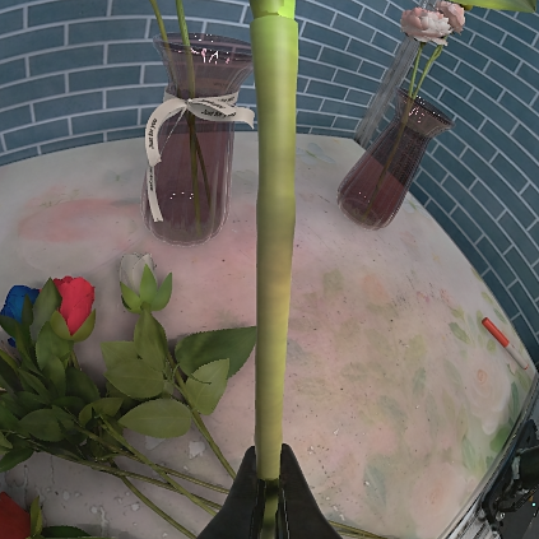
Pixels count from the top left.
Input: Give the lateral move that would center the gripper on the translucent glass vase at <382, 182>.
1) 6.5 in to the left 2) 6.5 in to the right
Output: 2
Input: What's the depth to the reddish glass vase at <185, 191>?
1) 17.8 in 2) 10.3 in
Output: 2
Input: how far left-right is the blue rose at <35, 329> relative to the hand
1) 7.4 in to the right 2) 7.4 in to the left
Output: 2
Input: how far left or right do the fingers have to go to be in line with the reddish glass vase at <185, 191>
1) 3.0 in to the left 2) 3.0 in to the right
Output: 1
